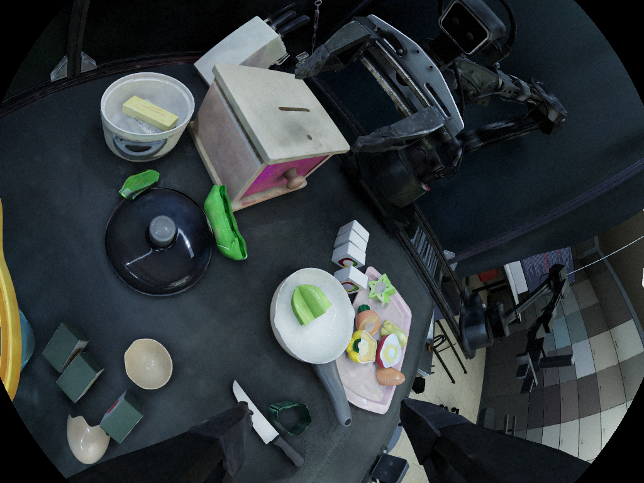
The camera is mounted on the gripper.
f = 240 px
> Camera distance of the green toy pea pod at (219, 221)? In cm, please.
24.0cm
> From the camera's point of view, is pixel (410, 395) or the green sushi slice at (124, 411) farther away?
pixel (410, 395)
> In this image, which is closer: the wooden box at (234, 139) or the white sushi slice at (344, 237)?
the wooden box
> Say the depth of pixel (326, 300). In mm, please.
286mm
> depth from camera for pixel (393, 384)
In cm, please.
31.7cm
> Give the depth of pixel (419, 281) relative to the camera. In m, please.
0.533m
